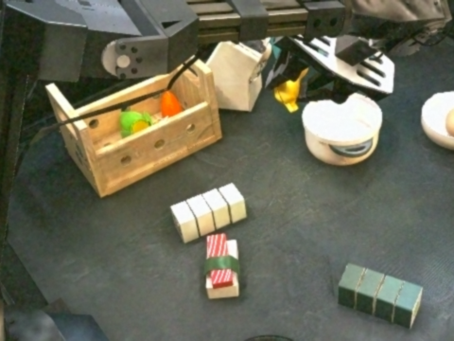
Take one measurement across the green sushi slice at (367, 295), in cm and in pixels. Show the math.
Real size ≈ 5.0 cm
Edge pixels: (362, 312), (375, 271)
Size in the image = √((375 - 362)² + (312 - 271)²) = 43 px
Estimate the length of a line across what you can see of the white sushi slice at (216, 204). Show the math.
Real size ≈ 5.1 cm
Edge pixels: (210, 190), (225, 226)
Size in the image = √((225 - 210)² + (226 - 190)²) = 39 px
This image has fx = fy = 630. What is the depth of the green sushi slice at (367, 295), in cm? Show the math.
Depth = focal length × real size / size in the image = 630 × 5.0 / 43 = 73.3 cm
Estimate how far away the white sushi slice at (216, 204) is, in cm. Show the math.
Depth = focal length × real size / size in the image = 630 × 5.1 / 39 = 82.4 cm
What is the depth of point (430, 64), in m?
1.091
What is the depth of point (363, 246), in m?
0.803
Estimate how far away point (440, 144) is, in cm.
91.8
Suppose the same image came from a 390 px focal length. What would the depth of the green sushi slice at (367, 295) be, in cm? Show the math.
Depth = focal length × real size / size in the image = 390 × 5.0 / 43 = 45.3 cm
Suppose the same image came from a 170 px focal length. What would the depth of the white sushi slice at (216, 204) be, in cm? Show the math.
Depth = focal length × real size / size in the image = 170 × 5.1 / 39 = 22.2 cm
